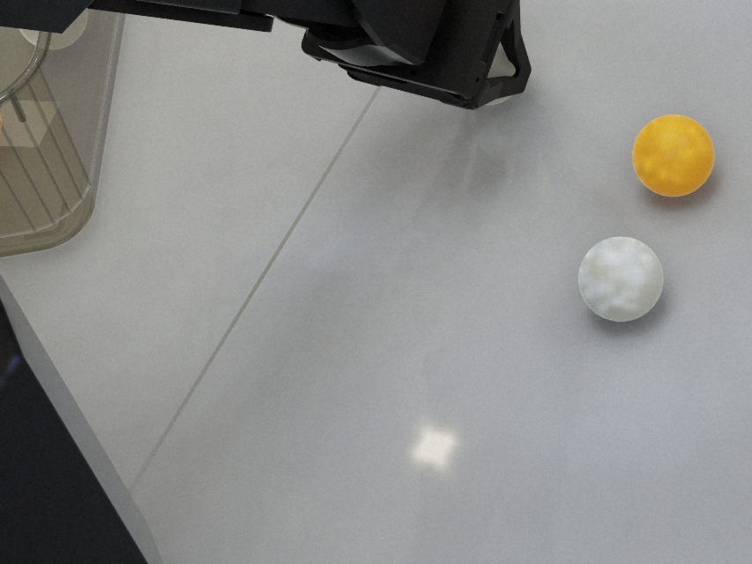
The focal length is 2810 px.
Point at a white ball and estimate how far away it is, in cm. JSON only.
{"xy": [606, 272], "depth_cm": 132.3}
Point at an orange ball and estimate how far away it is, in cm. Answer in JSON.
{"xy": [666, 167], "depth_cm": 136.8}
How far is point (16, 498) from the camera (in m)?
1.100
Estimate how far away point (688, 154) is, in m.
1.367
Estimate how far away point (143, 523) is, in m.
1.274
